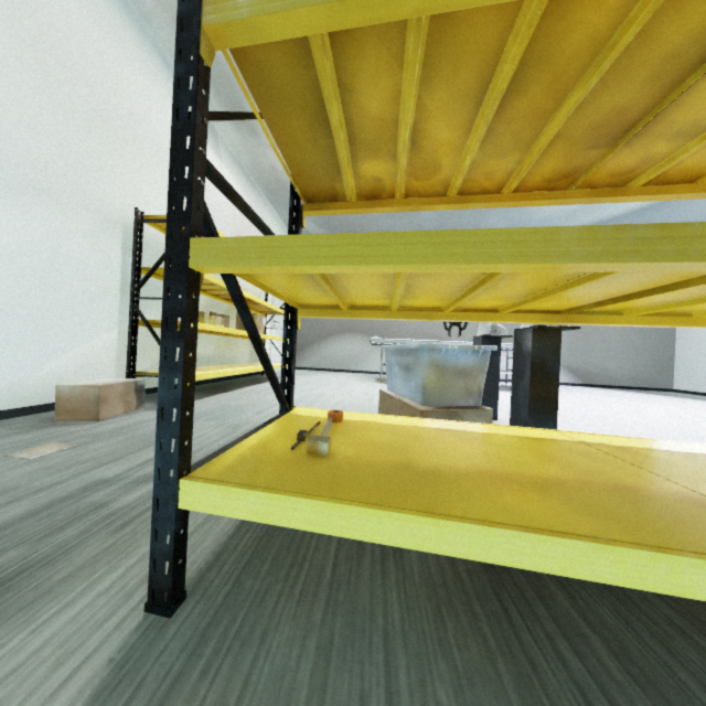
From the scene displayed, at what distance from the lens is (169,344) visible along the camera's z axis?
0.349 m

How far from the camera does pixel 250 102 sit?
487 mm

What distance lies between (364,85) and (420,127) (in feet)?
0.551

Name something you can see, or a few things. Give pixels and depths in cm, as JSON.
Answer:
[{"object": "translucent plastic box", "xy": [466, 376], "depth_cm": 103.5}]

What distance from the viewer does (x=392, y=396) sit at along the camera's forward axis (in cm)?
125.4

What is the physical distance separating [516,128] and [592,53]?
13.7 cm

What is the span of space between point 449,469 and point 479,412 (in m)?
0.741

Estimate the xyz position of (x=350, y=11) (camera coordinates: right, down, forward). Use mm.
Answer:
(-4, -546, 329)

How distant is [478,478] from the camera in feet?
1.294

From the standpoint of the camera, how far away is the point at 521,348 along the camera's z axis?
1140 millimetres

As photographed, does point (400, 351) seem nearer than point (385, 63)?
No

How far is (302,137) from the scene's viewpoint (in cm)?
56.8

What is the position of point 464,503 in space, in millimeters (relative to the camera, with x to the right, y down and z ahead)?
(176, 237, 323)

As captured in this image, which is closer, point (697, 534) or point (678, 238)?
point (678, 238)

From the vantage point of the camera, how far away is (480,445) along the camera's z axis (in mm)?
548

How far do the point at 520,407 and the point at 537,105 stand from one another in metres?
1.191

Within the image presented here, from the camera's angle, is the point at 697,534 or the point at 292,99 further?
the point at 292,99

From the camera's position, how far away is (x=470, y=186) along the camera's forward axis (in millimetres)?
704
